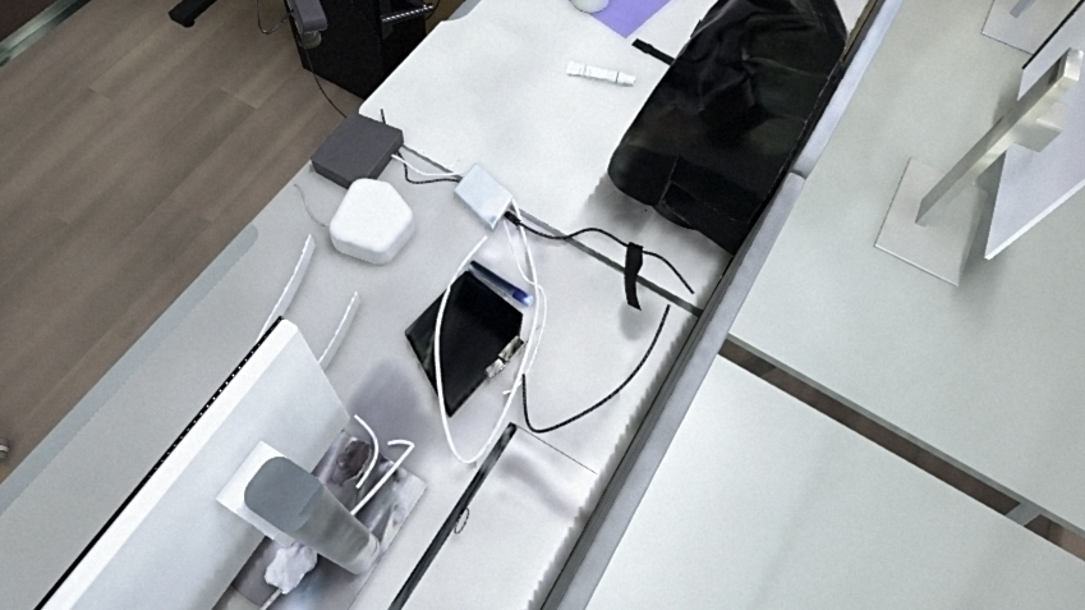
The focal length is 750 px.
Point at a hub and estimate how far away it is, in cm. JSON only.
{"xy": [487, 193], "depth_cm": 137.7}
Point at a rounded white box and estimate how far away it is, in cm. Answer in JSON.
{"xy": [380, 225], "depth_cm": 127.8}
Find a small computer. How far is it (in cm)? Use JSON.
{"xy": [343, 161], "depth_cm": 137.1}
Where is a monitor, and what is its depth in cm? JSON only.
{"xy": [242, 446], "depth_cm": 75.8}
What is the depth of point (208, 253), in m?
2.11
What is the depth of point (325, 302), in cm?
128.0
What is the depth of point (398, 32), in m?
2.17
